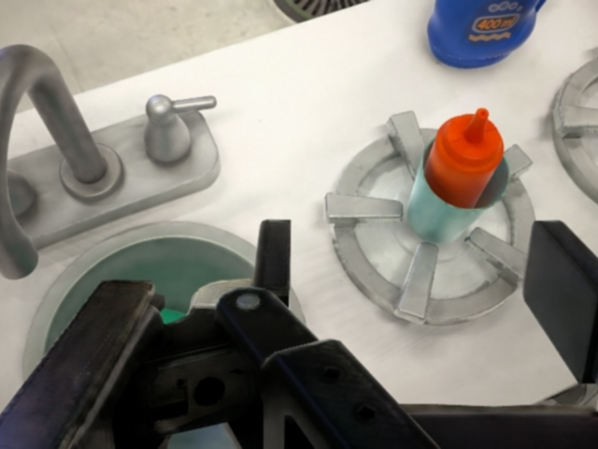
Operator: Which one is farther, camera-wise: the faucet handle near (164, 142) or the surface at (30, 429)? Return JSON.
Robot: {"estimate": "faucet handle near (164, 142)"}
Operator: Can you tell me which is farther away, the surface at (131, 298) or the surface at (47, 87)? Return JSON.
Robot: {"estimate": "surface at (47, 87)"}
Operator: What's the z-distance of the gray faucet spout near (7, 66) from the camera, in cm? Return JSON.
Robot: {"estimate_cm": 27.6}
